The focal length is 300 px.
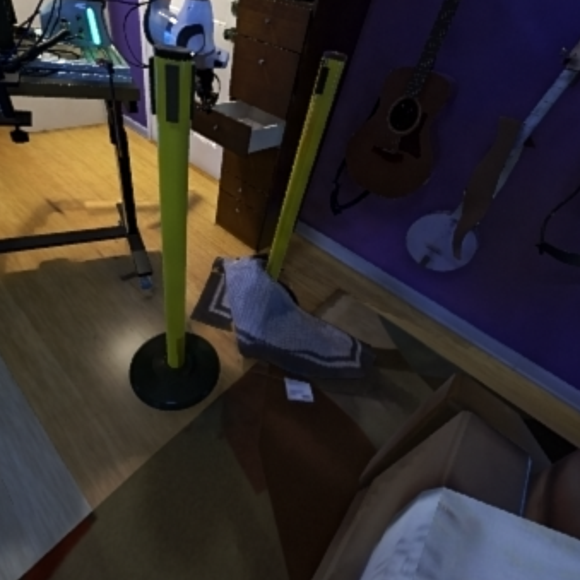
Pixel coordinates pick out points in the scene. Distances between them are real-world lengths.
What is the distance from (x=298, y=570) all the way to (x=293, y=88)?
1635 mm

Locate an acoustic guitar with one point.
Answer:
(390, 156)

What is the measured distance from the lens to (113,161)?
212.7cm

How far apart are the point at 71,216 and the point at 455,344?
7.391 ft

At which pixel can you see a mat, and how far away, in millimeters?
(245,281), 1296 millimeters

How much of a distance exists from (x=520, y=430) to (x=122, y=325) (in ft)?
4.25

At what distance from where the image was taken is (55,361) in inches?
40.15

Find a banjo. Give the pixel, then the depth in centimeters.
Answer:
[447, 242], 148.0 centimeters

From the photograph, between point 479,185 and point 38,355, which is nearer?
point 38,355

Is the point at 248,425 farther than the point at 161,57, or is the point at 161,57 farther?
the point at 248,425

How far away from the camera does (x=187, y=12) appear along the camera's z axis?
2.655 feet

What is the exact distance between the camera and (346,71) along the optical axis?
1438 millimetres

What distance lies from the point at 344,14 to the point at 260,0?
32.7cm

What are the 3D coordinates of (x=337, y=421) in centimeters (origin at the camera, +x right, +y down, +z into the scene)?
(15.9, 50.6, 119.8)

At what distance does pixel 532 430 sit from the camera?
4.756 feet

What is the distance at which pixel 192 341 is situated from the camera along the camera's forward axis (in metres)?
1.20

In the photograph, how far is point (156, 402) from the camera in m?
1.00

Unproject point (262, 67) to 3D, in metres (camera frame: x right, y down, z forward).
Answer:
(-0.136, -0.926, 1.238)

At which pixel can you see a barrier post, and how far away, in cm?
(189, 365), 111.0 cm

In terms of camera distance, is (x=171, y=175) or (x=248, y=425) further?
(x=248, y=425)

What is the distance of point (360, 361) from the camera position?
1.36 m
